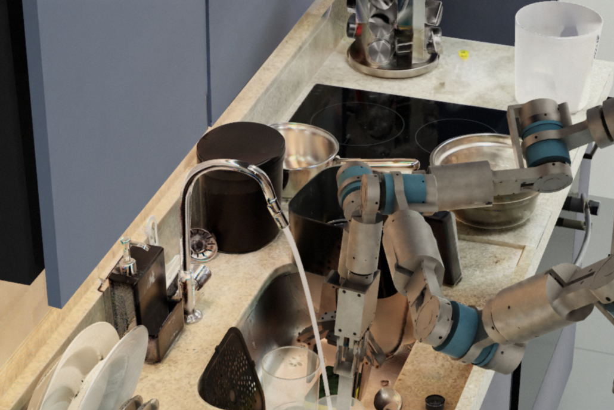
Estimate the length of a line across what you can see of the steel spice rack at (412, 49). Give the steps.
Actual size ≈ 17.4 cm
Opposite edges: (355, 39), (440, 39)
Apparent size = 440 - 355 = 85 px
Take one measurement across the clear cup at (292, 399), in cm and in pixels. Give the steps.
Actual size ≈ 7.5 cm
Opposite edges: (265, 399), (318, 399)
Apparent size = 318 - 265 = 53 px
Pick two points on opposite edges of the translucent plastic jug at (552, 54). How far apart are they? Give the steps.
Actual size ≈ 15.6 cm
Opposite edges: (515, 47), (594, 62)
Apparent size = √((594 - 515)² + (62 - 47)²) = 80 px
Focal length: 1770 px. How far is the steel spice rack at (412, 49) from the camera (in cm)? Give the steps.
Distance = focal length × actual size / apparent size = 1770 × 17.4 / 85 = 362.3 cm
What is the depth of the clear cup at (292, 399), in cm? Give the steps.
Distance = focal length × actual size / apparent size = 1770 × 7.5 / 53 = 250.5 cm
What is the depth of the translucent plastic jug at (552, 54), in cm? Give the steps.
Distance = focal length × actual size / apparent size = 1770 × 15.6 / 80 = 345.1 cm
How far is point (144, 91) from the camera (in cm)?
191.6
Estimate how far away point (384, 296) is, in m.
2.895
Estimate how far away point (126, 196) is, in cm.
192.1
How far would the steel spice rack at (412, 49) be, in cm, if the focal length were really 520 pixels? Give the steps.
Distance = focal length × actual size / apparent size = 520 × 17.4 / 85 = 106.4 cm
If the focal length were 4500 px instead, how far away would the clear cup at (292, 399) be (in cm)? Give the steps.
Distance = focal length × actual size / apparent size = 4500 × 7.5 / 53 = 636.8 cm
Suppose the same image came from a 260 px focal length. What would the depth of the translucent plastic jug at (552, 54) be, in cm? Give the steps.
Distance = focal length × actual size / apparent size = 260 × 15.6 / 80 = 50.7 cm
